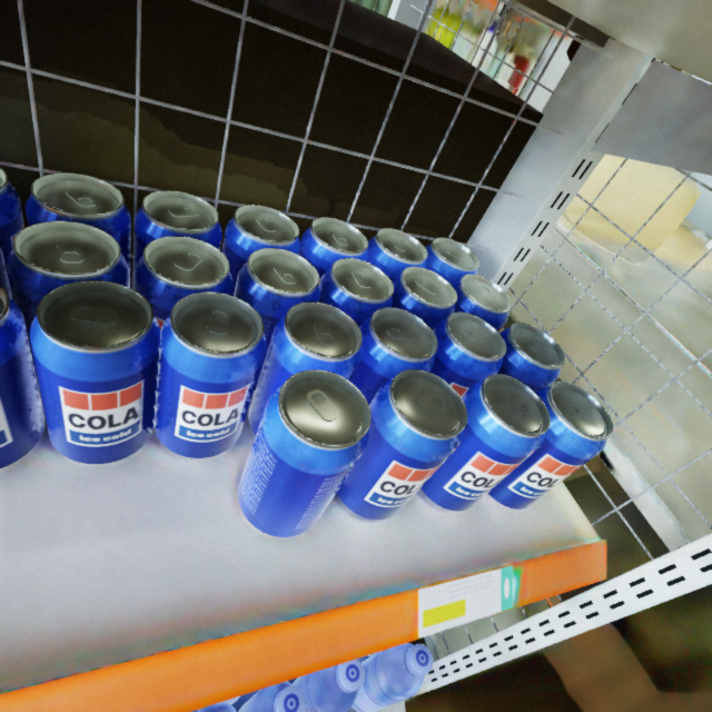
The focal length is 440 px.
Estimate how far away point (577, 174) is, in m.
0.427
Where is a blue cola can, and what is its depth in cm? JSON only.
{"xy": [229, 354], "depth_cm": 24.7}
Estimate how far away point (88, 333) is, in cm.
22.6
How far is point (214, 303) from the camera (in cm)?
27.5
